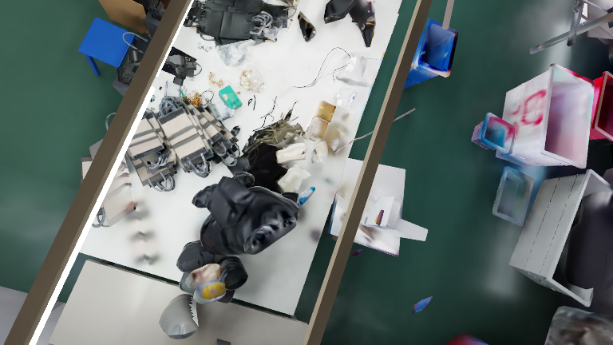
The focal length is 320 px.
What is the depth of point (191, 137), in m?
2.097
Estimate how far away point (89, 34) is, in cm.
237.8
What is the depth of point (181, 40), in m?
2.299
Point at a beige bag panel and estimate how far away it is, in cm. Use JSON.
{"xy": [182, 130], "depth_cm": 210.8}
